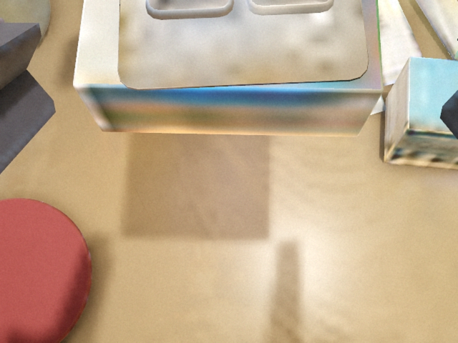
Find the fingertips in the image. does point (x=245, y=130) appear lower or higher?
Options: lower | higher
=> lower
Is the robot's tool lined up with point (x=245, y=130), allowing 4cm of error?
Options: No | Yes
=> Yes
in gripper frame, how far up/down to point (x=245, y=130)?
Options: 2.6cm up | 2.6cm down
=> 2.6cm down
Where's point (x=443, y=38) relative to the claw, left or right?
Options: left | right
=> right
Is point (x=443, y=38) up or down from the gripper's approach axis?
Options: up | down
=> down
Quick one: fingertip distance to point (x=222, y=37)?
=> 0.8cm
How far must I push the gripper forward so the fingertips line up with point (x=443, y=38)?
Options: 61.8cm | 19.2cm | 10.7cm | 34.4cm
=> 19.2cm
